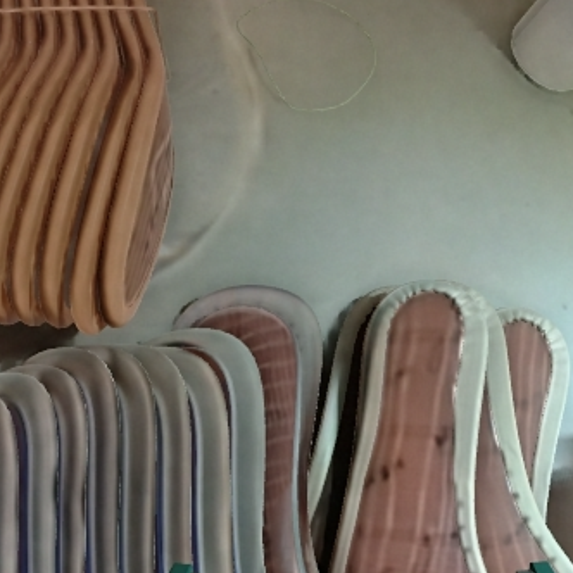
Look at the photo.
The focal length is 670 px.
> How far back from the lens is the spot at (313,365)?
0.276 meters
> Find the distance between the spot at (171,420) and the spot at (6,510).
0.074 meters
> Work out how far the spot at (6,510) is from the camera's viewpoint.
0.228 meters
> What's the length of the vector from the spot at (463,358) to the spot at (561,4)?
0.210 meters
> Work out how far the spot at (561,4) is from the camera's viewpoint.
0.327 meters
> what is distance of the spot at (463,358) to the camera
0.279 meters
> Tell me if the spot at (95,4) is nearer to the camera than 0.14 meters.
no
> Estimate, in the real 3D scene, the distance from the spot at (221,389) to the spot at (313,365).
0.041 meters
